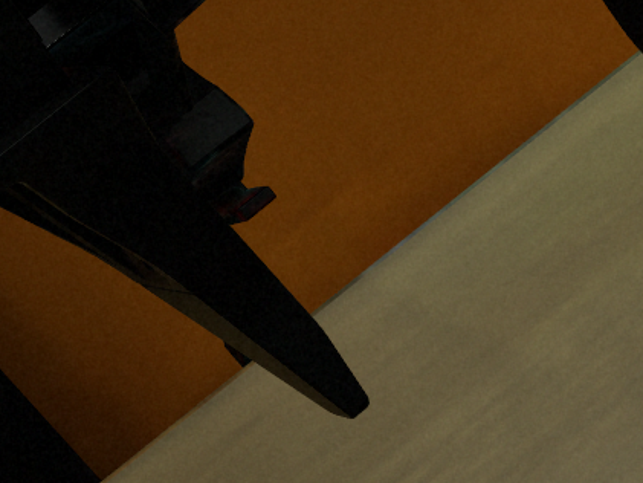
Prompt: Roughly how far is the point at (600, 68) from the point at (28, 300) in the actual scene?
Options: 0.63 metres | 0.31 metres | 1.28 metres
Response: 0.31 metres

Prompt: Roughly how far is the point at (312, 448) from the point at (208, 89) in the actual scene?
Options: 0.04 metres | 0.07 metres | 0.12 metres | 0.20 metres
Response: 0.12 metres

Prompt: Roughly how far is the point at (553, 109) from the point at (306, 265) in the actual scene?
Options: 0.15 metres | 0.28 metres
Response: 0.15 metres

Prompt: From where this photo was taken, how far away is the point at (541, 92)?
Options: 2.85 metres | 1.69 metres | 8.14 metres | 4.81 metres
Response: 1.69 metres

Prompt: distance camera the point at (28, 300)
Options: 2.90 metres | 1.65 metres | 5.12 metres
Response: 1.65 metres

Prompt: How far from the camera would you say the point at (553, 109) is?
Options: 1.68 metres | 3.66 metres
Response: 1.68 metres

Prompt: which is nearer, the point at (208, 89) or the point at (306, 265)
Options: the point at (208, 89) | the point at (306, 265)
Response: the point at (208, 89)

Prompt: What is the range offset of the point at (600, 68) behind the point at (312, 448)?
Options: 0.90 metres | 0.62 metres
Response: 0.90 metres

